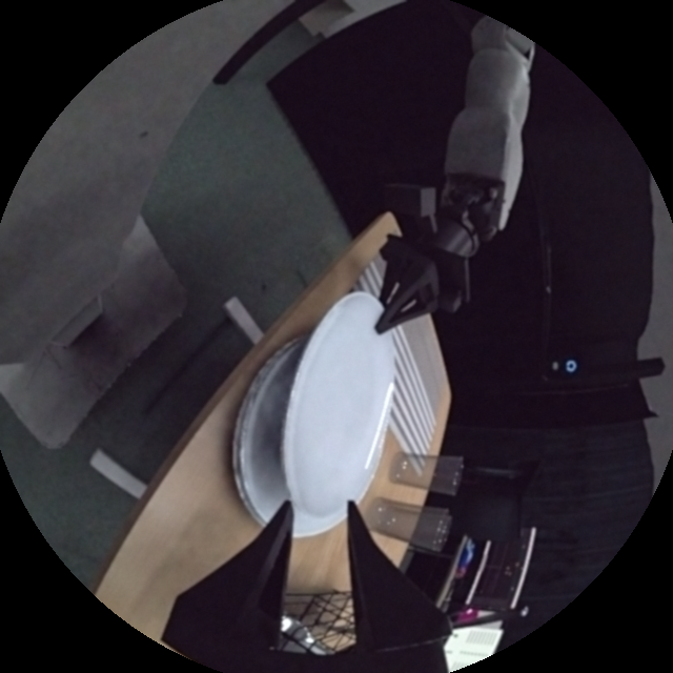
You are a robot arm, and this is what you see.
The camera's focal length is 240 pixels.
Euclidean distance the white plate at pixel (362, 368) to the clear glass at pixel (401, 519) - 219 millimetres.
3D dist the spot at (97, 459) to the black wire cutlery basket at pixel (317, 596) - 685 millimetres.
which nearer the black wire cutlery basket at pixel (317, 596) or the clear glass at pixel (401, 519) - The black wire cutlery basket.
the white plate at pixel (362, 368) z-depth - 234 millimetres.
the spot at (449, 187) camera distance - 270 millimetres.
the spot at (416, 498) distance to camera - 460 millimetres.
